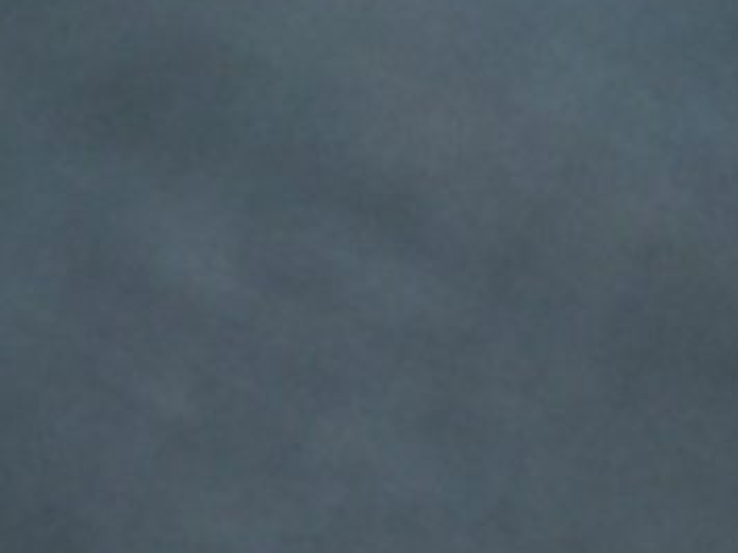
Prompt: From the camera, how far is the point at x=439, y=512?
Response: 26.3 centimeters.

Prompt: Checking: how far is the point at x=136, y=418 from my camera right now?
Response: 26.6 centimeters.

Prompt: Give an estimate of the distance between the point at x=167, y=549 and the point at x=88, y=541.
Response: 0.9 centimeters.

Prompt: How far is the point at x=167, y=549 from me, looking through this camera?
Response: 26.6 centimeters.

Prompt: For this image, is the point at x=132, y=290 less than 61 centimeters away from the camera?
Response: Yes.

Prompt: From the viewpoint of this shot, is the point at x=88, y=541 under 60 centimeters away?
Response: Yes.

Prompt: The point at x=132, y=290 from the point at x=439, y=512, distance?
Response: 4.3 centimeters.

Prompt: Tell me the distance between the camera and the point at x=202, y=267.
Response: 26.4 centimeters.

